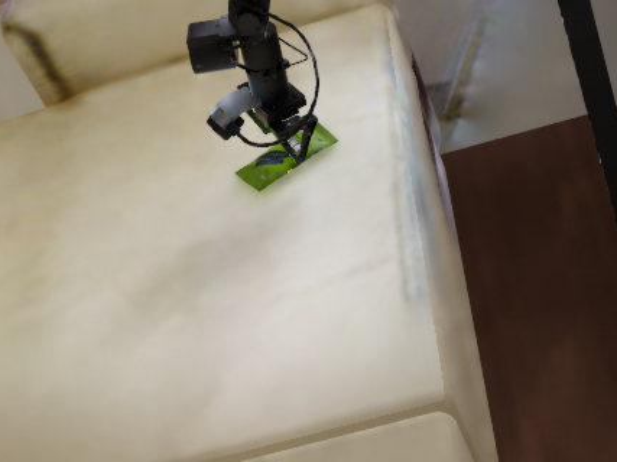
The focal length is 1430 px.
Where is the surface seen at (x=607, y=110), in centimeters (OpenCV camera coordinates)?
(43.9, -17.7, 209.7)

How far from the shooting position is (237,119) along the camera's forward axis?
2.066 metres

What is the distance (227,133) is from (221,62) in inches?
4.25

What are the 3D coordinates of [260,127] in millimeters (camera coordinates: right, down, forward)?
(-72, -157, 2169)

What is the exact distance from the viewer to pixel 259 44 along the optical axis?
2002mm

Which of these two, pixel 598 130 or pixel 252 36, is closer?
pixel 252 36

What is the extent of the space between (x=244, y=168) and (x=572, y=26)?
1.764 ft

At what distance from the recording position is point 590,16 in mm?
1979

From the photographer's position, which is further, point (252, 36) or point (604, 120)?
point (604, 120)

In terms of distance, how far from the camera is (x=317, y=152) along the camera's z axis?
2144 millimetres

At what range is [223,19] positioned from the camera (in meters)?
2.022

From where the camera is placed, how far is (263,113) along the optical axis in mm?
2052

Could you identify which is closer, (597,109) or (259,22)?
(259,22)

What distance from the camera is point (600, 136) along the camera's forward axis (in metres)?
2.131

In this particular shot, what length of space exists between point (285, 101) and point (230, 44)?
11.7 centimetres

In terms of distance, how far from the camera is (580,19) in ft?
6.501

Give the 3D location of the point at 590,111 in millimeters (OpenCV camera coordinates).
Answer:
(413, -175, 2097)

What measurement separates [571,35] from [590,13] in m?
0.042

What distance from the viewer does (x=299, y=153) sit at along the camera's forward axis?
6.914 feet

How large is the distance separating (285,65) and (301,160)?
0.147 m

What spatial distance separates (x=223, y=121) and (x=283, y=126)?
0.087 metres
